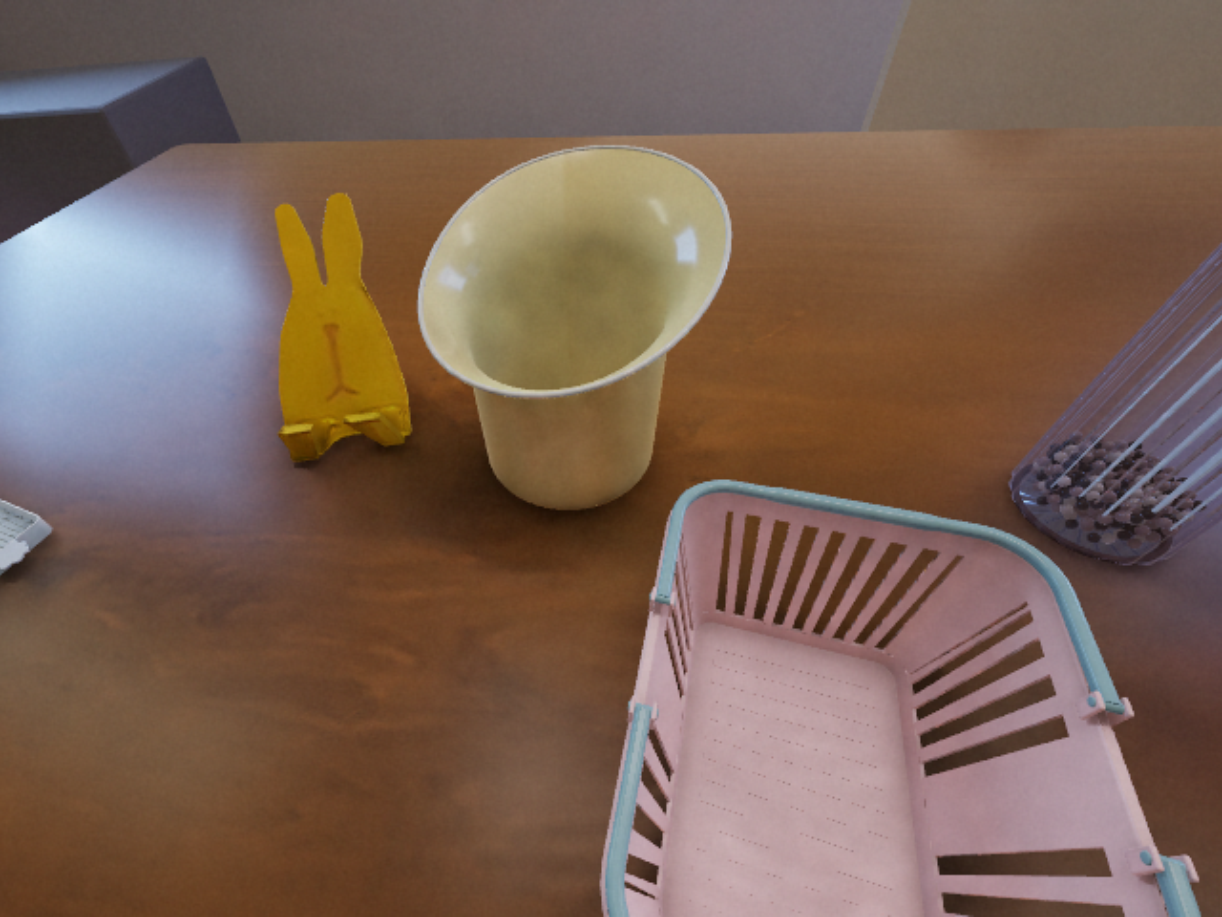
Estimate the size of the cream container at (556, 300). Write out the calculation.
Real size ≈ 19.2 cm
Edge pixels: (494, 471), (624, 145)
Size in pixels = sqrt((624 - 494)^2 + (471 - 145)^2) = 351 px
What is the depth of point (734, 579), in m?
0.244
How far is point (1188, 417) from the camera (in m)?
0.219
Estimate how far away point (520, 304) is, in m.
0.328
